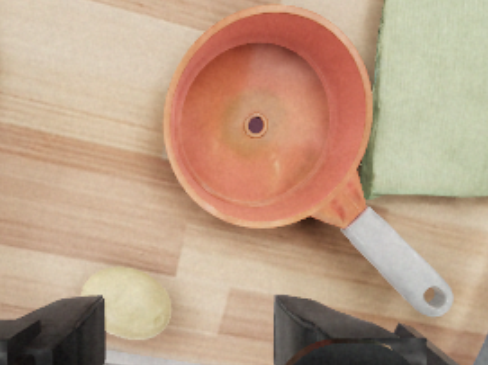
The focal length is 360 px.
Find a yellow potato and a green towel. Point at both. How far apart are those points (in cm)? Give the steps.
Yellow potato: pixel (132, 302), depth ~ 16.1 cm
Green towel: pixel (474, 72), depth ~ 16.1 cm
Offset across the image ~ 18.4 cm
Depth offset = 16.1 - 16.1 = 0.0 cm
Distance = sqrt(offset across the image**2 + depth offset**2) = sqrt(18.4**2 + 0.0**2) = 18.4 cm
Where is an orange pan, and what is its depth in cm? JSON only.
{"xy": [274, 72], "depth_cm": 16.6}
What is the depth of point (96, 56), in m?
0.16
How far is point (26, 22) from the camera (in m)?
0.16
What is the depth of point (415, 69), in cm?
15.8
